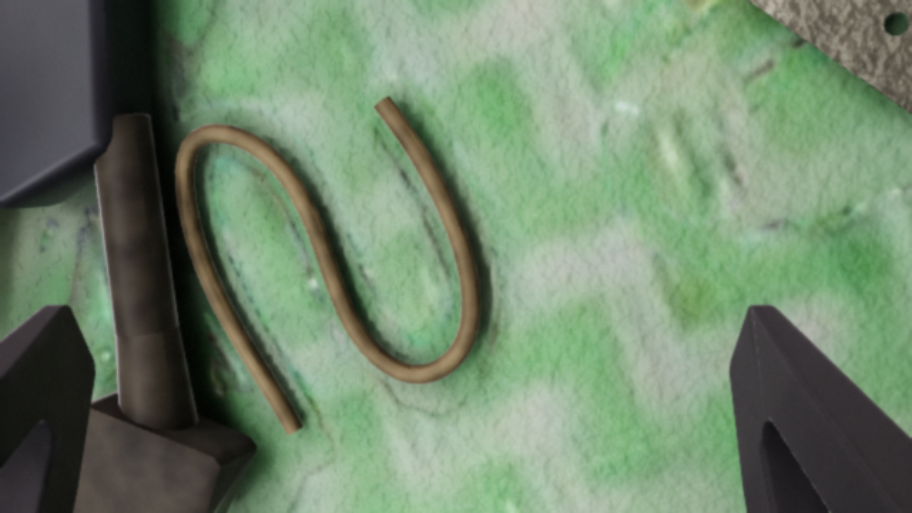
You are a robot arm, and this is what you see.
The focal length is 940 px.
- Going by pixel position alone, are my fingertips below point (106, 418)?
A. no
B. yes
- A.
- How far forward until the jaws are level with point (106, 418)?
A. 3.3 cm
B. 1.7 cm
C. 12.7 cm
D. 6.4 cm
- D.
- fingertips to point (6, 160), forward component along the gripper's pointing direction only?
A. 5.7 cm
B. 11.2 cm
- B.
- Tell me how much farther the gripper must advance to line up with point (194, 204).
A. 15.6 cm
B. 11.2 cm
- B.
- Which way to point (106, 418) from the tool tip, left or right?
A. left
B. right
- A.
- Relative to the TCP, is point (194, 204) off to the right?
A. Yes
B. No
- B.
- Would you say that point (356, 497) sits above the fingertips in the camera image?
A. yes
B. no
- B.
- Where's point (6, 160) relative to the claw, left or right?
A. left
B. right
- A.
